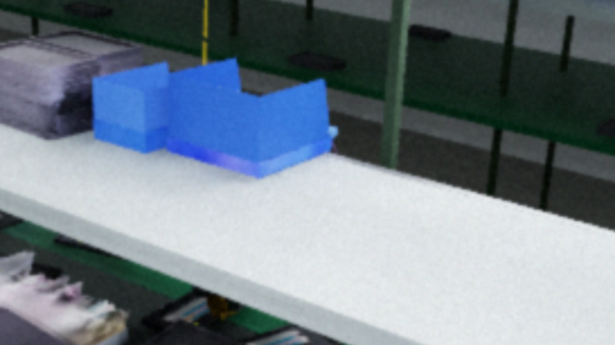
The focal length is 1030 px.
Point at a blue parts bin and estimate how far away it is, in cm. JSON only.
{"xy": [298, 122], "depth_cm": 221.0}
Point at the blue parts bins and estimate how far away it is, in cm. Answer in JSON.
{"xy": [125, 98], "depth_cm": 223.8}
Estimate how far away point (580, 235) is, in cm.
198.1
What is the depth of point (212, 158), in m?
2.200
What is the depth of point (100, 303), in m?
2.099
